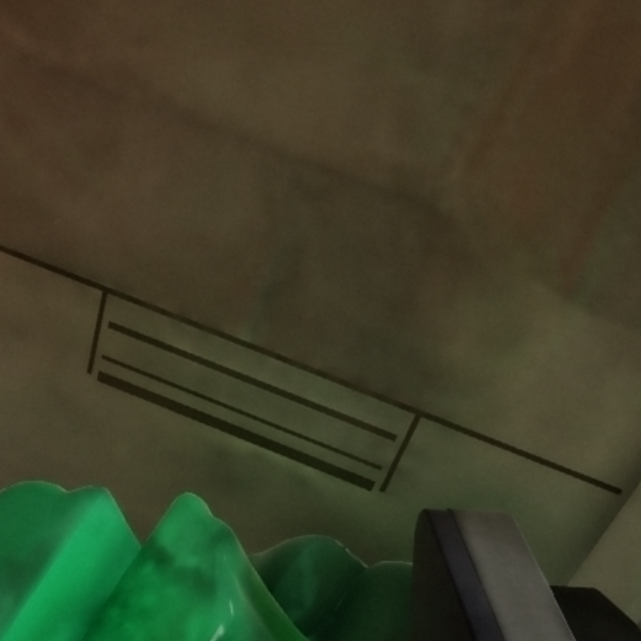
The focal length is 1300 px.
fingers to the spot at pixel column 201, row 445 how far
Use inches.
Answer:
1.7 in
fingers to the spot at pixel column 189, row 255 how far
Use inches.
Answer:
1.6 in
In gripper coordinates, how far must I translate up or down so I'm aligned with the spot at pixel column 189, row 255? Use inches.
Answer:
0.7 in up
